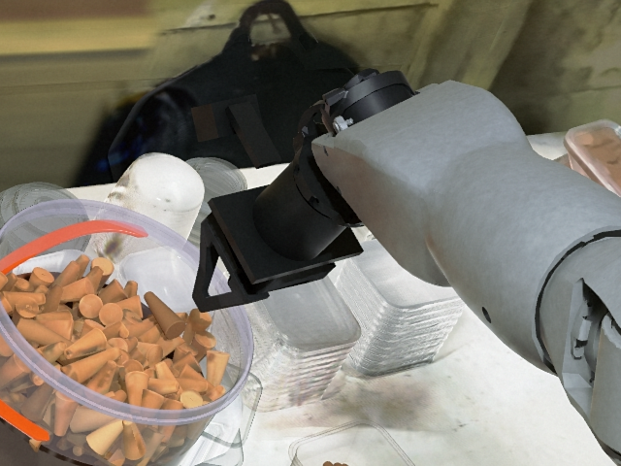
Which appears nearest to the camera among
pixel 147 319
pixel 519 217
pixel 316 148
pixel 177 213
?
pixel 519 217

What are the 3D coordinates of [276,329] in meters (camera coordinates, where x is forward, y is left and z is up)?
(2.140, 0.027, -0.075)

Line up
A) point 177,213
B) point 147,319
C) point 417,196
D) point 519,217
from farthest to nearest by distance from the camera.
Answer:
point 177,213
point 147,319
point 417,196
point 519,217

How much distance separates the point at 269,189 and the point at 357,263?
36.0cm

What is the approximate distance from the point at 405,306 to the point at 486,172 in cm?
60.3

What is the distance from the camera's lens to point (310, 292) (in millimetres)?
2197

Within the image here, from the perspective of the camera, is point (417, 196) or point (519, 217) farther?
point (417, 196)

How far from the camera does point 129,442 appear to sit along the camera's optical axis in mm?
1876

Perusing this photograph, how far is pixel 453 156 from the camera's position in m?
1.65

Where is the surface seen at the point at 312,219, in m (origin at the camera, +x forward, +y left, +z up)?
(1.835, -0.002, 0.009)

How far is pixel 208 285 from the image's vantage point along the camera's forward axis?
1931 millimetres

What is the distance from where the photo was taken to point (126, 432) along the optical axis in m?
1.87

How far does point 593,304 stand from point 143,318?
618 millimetres

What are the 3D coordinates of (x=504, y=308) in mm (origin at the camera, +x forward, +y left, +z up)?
(1534, -107, -42)

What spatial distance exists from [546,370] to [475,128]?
0.623ft

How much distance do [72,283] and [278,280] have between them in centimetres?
19.2

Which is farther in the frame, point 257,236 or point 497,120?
point 257,236

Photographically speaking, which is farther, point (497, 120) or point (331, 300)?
point (331, 300)

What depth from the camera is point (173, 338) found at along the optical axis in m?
1.98

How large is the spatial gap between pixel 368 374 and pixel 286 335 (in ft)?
0.43

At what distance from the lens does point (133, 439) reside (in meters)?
1.87

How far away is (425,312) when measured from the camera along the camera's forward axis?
87.35 inches

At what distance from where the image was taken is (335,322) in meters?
2.18
